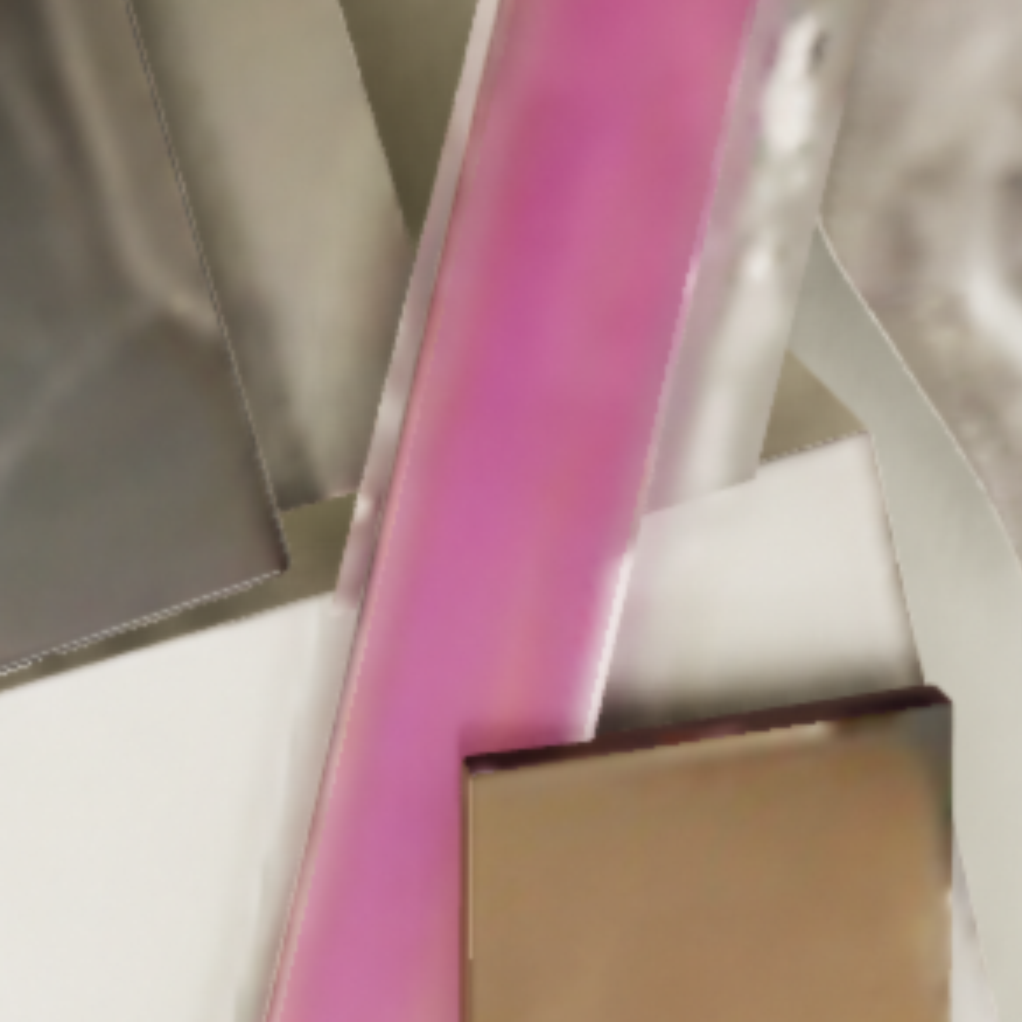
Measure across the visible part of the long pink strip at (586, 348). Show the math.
Physical size ≈ 3.8 cm
Edges: (404, 304), (772, 394)
Size in the image = √((772 - 404)² + (394 - 304)²) = 379 px
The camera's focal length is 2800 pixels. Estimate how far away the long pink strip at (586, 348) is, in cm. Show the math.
Distance = focal length × physical size / size in the image = 2800 × 3.8 / 379 = 28.1 cm
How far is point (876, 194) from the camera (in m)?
0.296
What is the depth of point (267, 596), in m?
0.284
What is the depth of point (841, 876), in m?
0.278
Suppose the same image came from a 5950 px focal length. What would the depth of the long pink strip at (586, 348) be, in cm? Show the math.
Distance = focal length × physical size / size in the image = 5950 × 3.8 / 379 = 59.7 cm
